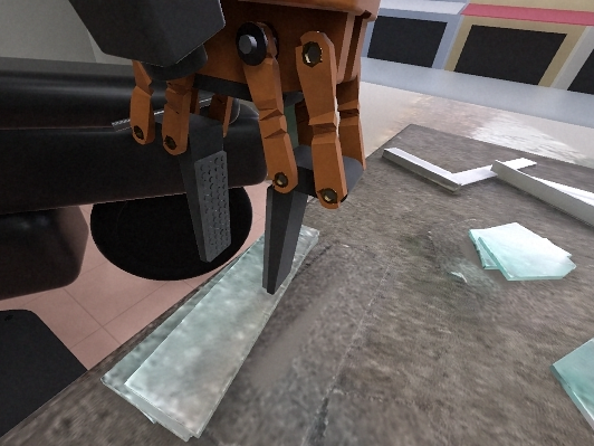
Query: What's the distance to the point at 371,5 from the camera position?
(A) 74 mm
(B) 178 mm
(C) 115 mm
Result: A
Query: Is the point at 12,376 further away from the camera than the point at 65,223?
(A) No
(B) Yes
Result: A
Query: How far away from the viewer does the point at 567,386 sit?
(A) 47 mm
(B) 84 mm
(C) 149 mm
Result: C
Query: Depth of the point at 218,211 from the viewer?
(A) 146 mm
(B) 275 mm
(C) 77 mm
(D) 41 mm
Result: A
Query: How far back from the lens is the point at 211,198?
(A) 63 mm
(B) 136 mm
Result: B
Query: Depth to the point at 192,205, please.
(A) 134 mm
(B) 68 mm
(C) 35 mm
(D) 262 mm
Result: A
